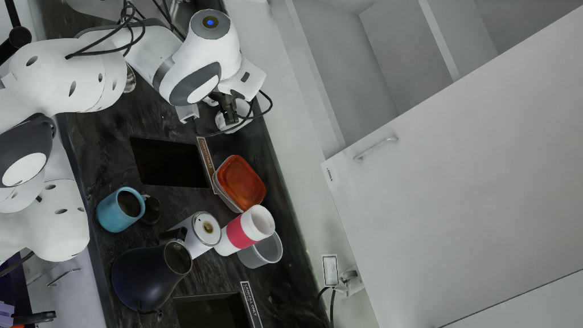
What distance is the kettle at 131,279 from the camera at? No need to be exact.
1.7 meters

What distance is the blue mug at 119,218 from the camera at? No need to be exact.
1.8 meters

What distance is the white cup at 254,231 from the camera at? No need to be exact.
2.0 meters

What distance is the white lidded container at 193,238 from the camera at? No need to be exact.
1.9 meters

